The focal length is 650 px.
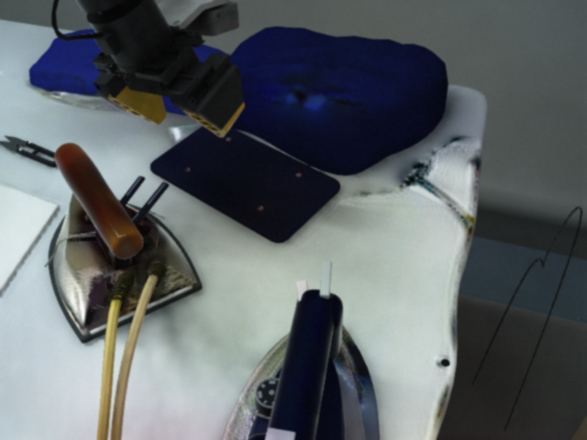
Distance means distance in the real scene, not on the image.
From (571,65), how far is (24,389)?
45.50 inches

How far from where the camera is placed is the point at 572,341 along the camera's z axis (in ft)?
4.77

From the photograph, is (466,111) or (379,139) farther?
(466,111)

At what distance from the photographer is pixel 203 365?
0.59 m

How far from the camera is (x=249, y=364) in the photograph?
0.59 m

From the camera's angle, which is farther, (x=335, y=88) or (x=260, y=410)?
(x=335, y=88)

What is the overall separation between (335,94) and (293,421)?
41.5cm

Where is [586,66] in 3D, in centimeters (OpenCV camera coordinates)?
(57.7, -30.2, 127.6)

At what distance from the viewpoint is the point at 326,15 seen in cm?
137.9

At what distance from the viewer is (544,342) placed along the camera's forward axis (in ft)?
4.77

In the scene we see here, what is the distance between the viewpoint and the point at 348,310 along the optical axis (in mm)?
628

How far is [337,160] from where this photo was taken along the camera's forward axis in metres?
0.75

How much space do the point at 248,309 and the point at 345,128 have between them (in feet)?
0.76

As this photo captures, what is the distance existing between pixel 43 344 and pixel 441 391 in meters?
0.37

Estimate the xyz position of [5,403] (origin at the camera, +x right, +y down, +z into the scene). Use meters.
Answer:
(-0.251, 0.160, 0.565)

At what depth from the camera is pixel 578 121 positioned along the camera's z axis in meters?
1.36

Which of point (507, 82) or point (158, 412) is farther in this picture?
point (507, 82)
